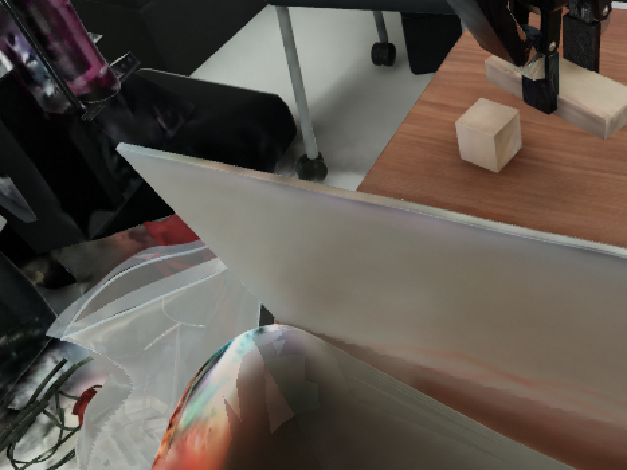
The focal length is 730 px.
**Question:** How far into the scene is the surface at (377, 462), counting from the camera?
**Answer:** Around 0.41 meters.

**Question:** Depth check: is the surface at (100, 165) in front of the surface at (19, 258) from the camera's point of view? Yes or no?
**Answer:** yes

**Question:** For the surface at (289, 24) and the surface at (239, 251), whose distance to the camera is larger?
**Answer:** The farther one is the surface at (289, 24).

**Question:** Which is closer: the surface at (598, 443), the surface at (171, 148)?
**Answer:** The surface at (598, 443), I think.

